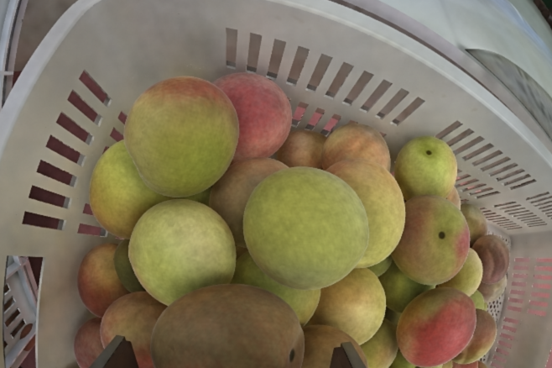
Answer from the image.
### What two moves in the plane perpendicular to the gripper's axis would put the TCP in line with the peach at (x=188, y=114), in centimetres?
left: 1.6cm and up: 8.8cm

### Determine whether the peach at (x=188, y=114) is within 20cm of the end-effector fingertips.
yes

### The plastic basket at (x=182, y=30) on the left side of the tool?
yes

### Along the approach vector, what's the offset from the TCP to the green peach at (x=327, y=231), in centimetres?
1.5cm

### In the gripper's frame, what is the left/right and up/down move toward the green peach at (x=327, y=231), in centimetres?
right: 3.4cm and up: 4.6cm

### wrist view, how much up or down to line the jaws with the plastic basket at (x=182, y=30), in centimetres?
up: 15.0cm

